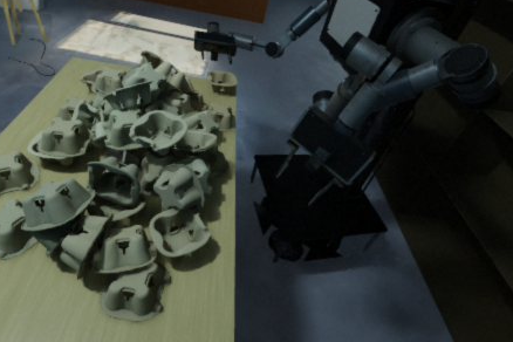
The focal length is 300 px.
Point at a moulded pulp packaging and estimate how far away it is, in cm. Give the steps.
Position in the image: (19, 175)
Endpoints: (3, 156), (11, 191)
Apparent size = √((11 − 3)² + (191 − 156)²) = 36 px
Physical size ≈ 7.8 cm
Distance from the camera = focal length × physical size / apparent size = 300 × 7.8 / 36 = 65.0 cm
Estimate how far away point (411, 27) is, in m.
0.721
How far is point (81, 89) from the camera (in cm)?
95.3
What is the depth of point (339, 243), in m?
1.431
